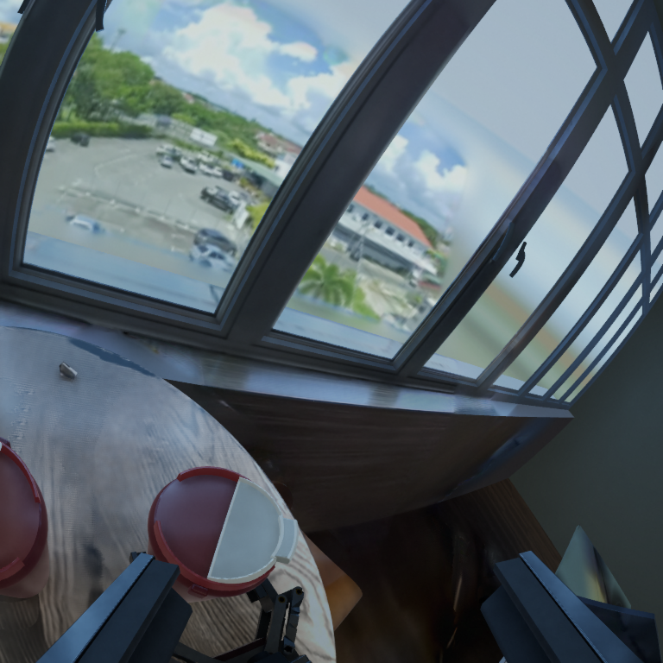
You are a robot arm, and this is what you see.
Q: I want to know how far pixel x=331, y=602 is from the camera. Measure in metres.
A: 0.637 metres
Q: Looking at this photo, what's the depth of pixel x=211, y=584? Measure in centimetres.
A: 13.7 centimetres
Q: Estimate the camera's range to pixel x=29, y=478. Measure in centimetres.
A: 11.6 centimetres
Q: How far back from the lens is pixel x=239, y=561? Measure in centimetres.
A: 15.6 centimetres
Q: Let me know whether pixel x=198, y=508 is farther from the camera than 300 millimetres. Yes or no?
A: no
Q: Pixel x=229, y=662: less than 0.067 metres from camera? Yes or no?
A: no
